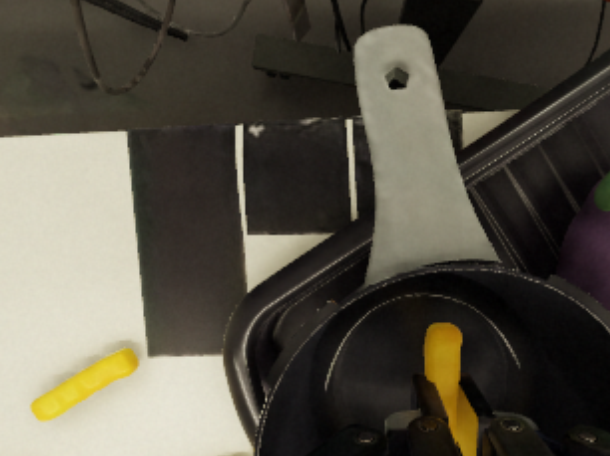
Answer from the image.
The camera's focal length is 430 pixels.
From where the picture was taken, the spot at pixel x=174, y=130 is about 20.7 cm away.
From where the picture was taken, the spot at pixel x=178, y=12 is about 99.8 cm away.
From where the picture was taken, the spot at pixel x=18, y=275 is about 22.0 cm away.
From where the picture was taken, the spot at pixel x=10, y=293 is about 22.1 cm away.
